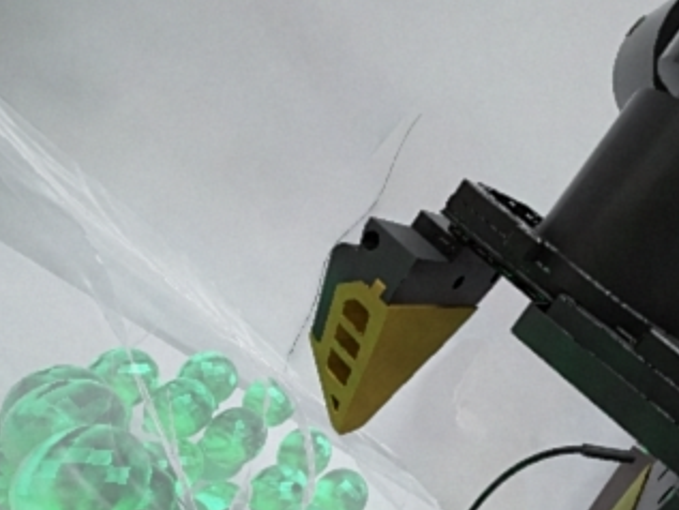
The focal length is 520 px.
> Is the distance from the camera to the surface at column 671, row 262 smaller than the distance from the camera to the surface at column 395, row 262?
yes
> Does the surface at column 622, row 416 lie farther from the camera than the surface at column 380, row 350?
no
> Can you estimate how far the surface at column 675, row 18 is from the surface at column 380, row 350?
Around 14.1cm.
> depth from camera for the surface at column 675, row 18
Estimated at 14.7cm.
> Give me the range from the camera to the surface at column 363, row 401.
I'd estimate 17.9cm.
